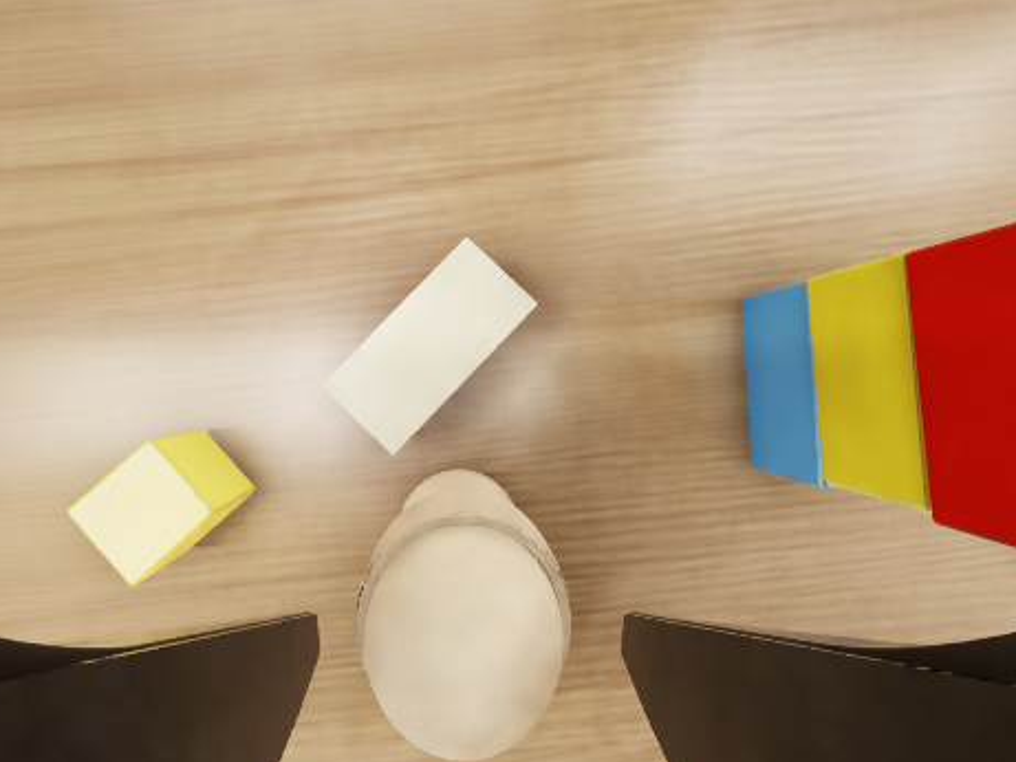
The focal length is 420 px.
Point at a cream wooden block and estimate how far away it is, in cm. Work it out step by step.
Position in the image: (391, 401)
Opposite edges: (357, 420), (502, 270)
Size in pixels = sqrt((502 - 357)^2 + (420 - 270)^2) = 209 px
True size ≈ 6.1 cm
Distance = focal length * true size / size in pixels = 420 * 6.1 / 209 = 12.3 cm
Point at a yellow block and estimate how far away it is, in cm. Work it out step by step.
Position in the image: (878, 373)
Opposite edges: (857, 264), (877, 497)
Size in pixels = sqrt((877 - 857)^2 + (497 - 264)^2) = 234 px
True size ≈ 5.9 cm
Distance = focal length * true size / size in pixels = 420 * 5.9 / 234 = 10.6 cm
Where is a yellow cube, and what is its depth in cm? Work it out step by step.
Position in the image: (170, 474)
Opposite edges: (125, 459), (196, 541)
Size in pixels = sqrt((196 - 125)^2 + (541 - 459)^2) = 108 px
True size ≈ 3.2 cm
Distance = focal length * true size / size in pixels = 420 * 3.2 / 108 = 12.4 cm
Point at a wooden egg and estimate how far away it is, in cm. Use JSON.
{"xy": [446, 635], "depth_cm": 7.3}
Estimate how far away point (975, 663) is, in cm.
3.5
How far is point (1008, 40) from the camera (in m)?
0.164
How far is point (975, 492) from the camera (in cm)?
8.4
